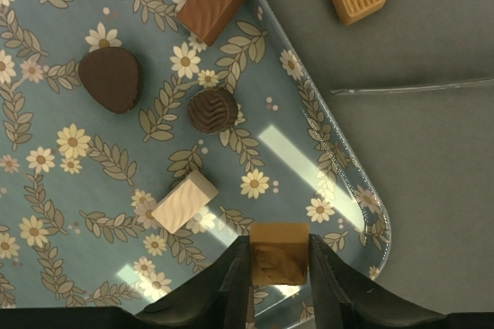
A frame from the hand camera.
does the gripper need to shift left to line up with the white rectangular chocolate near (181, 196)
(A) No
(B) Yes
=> B
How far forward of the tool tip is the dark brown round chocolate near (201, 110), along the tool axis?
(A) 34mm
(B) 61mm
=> B
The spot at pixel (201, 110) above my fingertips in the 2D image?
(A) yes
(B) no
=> A
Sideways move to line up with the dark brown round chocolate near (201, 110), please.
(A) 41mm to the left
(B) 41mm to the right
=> A
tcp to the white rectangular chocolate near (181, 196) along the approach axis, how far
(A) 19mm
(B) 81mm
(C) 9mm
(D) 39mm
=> D
